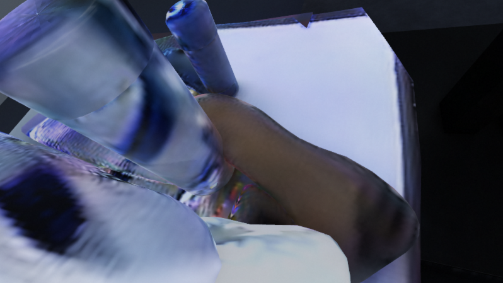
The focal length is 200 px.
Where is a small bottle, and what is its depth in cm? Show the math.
Pixel: (210, 51)
Opposite edges: (187, 57), (221, 43)
Apparent size = sqrt((221 - 187)^2 + (57 - 43)^2) = 37 px
Actual size ≈ 3.8 cm
Distance from the camera = focal length * actual size / apparent size = 200 * 3.8 / 37 = 20.5 cm
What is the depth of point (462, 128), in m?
0.394
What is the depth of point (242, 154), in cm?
16.8
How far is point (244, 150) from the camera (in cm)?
16.8
